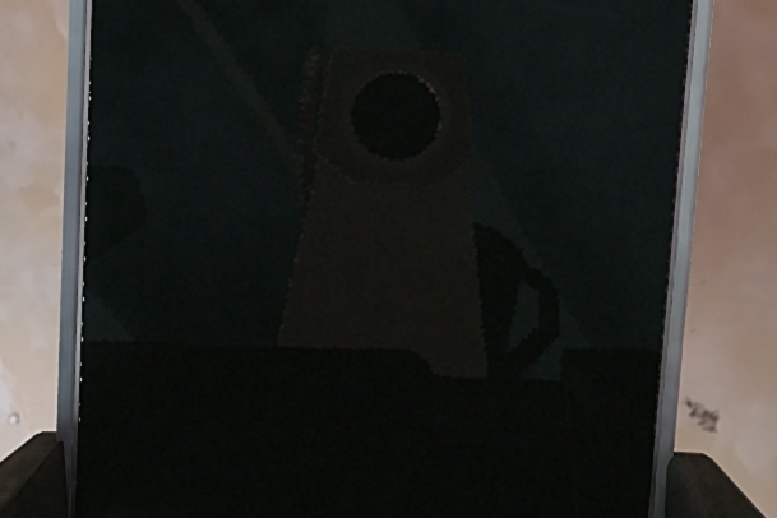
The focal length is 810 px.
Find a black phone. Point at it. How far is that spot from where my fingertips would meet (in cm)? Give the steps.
Where the fingertips would meet: at (368, 488), depth ≈ 10.1 cm
Black phone: at (291, 5), depth ≈ 9.2 cm
Ahead = object depth - fingertip depth = 9.2 - 10.1 = -0.9 cm
Right of the fingertips ≈ -0.8 cm
Down from the fingertips ≈ -5.9 cm
Distance = sqrt(ahead^2 + right^2 + down^2) = sqrt((-0.9)^2 + (-0.8)^2 + (-5.9)^2) = 6.0 cm
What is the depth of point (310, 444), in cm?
9.6
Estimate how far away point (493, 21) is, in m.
0.093
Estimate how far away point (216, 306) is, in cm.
9.5
